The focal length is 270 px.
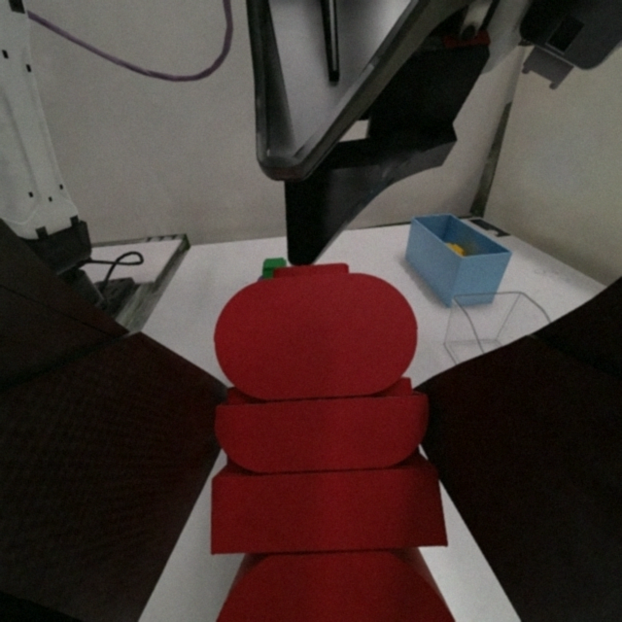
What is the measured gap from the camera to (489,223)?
65.3 cm

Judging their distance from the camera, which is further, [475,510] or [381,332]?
[381,332]

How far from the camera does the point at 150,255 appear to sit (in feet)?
1.906

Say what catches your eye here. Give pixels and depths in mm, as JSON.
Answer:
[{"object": "blue container", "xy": [440, 279], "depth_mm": 405}, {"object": "long red toy brick", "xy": [254, 512], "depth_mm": 75}]

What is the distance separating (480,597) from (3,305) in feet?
0.872

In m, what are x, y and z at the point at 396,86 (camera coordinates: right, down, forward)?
(0.042, -0.112, 0.135)

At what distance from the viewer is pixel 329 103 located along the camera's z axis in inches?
3.09

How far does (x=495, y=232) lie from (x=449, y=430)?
684 mm

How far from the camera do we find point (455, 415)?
6.8cm

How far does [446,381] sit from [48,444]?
3.03 inches

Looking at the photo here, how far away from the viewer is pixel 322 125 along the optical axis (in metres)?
0.075

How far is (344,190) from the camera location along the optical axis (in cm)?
14.9

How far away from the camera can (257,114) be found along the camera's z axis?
7.6 centimetres

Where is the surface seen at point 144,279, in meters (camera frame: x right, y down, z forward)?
(-0.307, -0.058, 0.499)

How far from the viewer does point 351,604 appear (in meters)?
0.070

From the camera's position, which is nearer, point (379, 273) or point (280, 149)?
point (280, 149)

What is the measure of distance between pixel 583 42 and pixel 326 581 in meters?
0.224

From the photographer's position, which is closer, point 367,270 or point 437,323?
point 437,323
